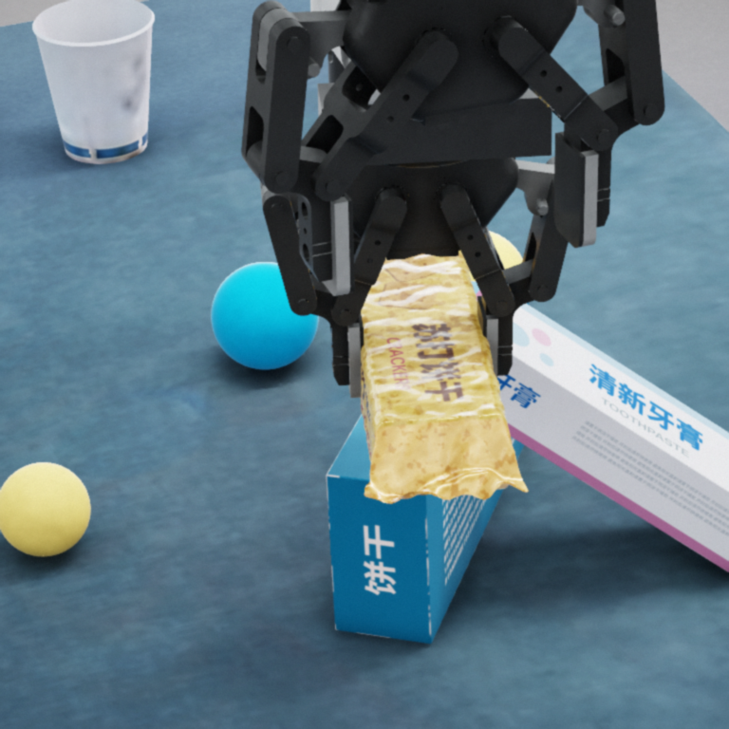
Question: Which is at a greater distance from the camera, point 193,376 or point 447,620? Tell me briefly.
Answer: point 193,376

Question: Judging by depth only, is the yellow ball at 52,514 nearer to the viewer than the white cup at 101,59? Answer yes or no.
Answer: yes

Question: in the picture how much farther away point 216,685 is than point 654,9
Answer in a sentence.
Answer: The gap is 0.35m.

